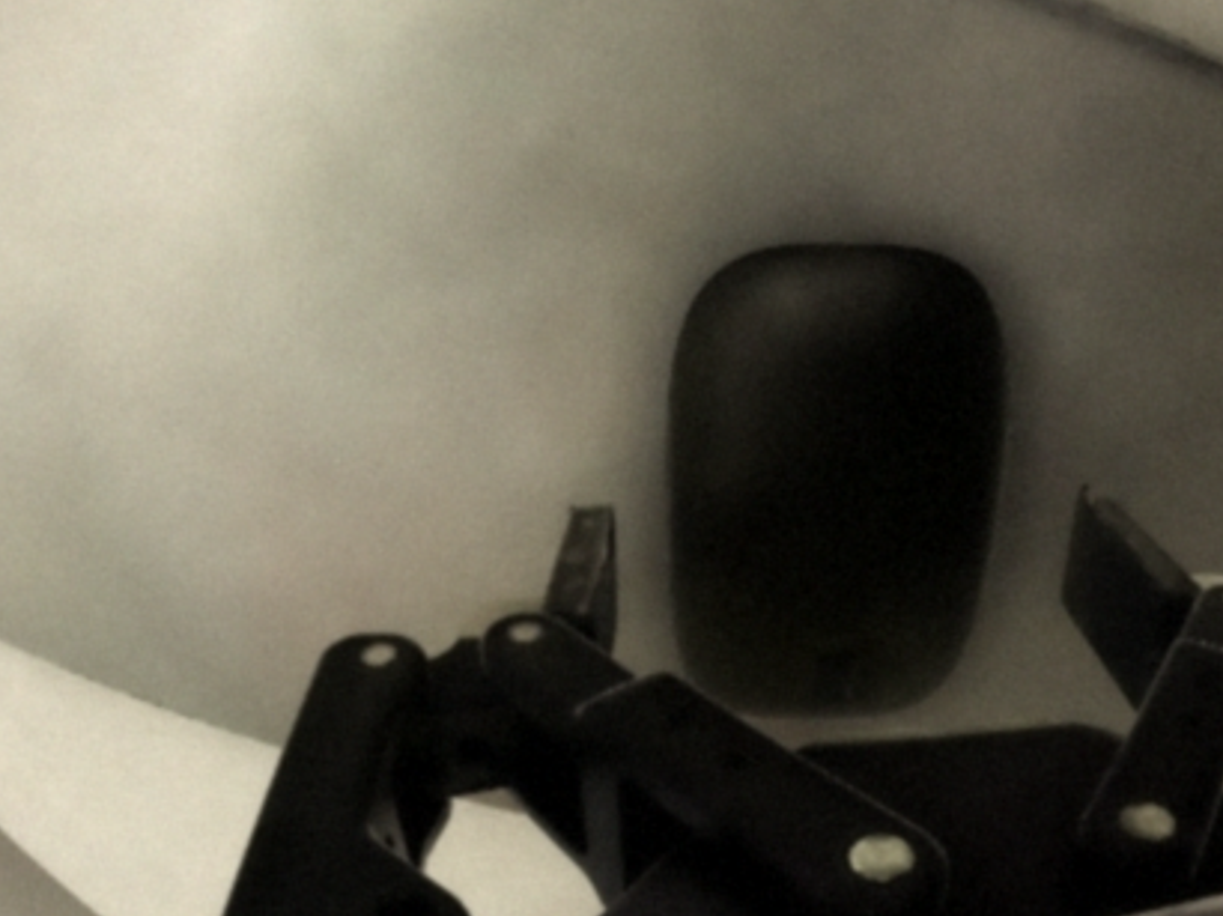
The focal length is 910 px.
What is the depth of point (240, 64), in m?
0.17
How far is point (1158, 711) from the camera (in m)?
0.09
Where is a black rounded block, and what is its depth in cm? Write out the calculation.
Pixel: (797, 592)
Opposite edges: (665, 481), (1005, 481)
Size in the image = 1005 - 665 = 340 px
True size ≈ 6.6 cm
Distance from the camera = focal length · true size / size in the image = 910 · 6.6 / 340 = 17.7 cm
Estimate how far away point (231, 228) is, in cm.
17.9
